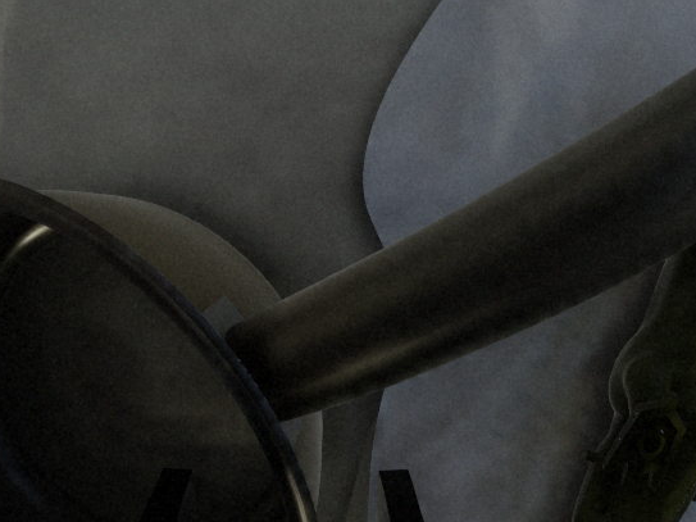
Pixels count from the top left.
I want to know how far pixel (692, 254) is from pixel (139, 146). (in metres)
Approx. 0.160 metres
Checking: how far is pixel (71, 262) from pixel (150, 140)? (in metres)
Approx. 0.047 metres
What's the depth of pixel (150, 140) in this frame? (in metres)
Approx. 0.183 metres
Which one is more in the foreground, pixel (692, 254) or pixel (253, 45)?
Pixel (692, 254)
